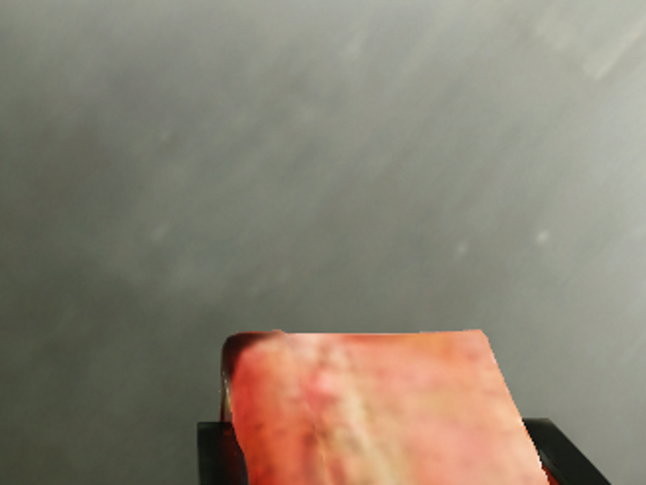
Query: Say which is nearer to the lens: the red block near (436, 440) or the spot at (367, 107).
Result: The red block near (436, 440).
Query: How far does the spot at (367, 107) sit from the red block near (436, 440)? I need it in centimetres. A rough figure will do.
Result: Approx. 15 centimetres.
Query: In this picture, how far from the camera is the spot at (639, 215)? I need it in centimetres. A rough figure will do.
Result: Approx. 31 centimetres.
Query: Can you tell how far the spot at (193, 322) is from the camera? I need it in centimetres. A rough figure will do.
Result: Approx. 30 centimetres.
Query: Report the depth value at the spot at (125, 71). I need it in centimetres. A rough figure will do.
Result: Approx. 28 centimetres.
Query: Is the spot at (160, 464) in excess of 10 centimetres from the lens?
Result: Yep.
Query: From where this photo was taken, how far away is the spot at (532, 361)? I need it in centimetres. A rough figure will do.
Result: Approx. 32 centimetres.
